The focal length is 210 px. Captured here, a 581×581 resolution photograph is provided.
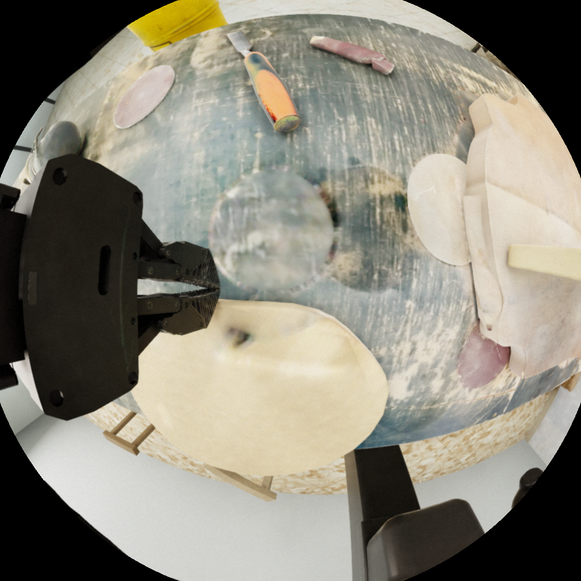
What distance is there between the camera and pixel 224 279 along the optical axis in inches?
8.36

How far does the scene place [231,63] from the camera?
0.519 feet

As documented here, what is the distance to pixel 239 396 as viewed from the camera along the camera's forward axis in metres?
0.213

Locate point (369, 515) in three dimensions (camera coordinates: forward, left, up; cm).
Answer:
(27.1, -18.2, -51.6)

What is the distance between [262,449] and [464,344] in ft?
0.951

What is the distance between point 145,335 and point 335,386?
0.579 feet

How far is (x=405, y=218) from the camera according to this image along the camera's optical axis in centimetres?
18.2

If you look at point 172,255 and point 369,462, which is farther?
point 369,462

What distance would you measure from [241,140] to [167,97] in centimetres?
16.2

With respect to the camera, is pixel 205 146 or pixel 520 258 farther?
pixel 205 146

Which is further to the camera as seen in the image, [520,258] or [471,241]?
[471,241]

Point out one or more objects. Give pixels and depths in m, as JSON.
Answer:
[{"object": "pale board", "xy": [528, 261], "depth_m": 0.105}, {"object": "purple sanding disc", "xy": [487, 362], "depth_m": 0.196}, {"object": "rolled sandpaper", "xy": [357, 56], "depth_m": 0.134}, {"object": "pale pinkish sanding disc", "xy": [131, 113], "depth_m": 0.178}, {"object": "whitish sanding disc", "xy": [436, 227], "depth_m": 0.177}, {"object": "round wooden board", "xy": [232, 393], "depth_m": 0.213}]

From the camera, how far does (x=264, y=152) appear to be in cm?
18.3

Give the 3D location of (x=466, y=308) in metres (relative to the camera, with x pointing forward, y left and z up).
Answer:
(0.190, -0.205, -0.021)

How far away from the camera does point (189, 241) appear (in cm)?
20.9

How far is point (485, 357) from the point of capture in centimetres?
19.5

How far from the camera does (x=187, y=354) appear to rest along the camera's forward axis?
0.210m

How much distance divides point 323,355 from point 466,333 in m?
0.182
